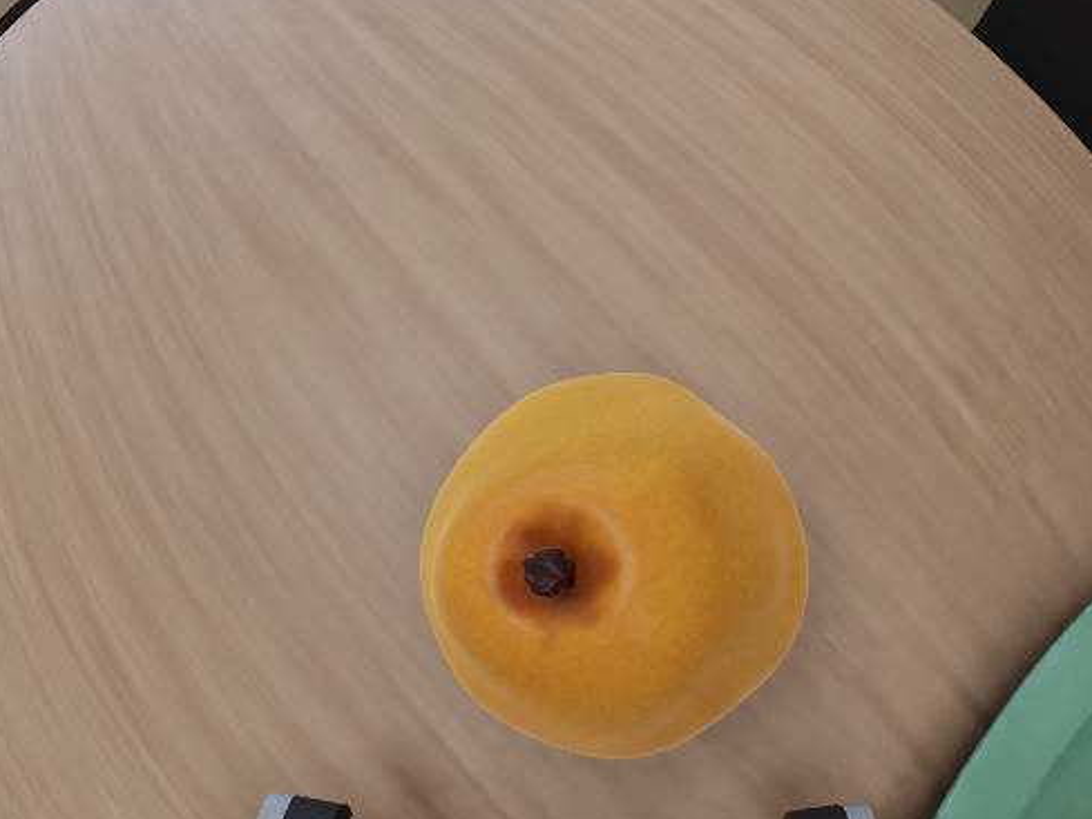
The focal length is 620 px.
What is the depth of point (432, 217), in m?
0.16
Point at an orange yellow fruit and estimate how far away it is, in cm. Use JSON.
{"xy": [575, 628], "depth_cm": 6.6}
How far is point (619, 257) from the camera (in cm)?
16.1
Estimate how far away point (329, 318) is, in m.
0.16
